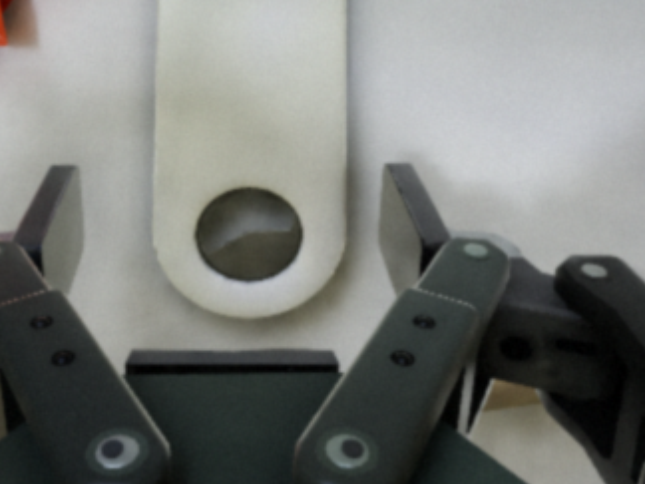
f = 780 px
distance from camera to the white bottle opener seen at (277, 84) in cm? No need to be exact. 18 centimeters.
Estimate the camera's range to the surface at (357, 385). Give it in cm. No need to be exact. 10 centimeters.
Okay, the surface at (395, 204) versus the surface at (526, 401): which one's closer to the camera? The surface at (395, 204).
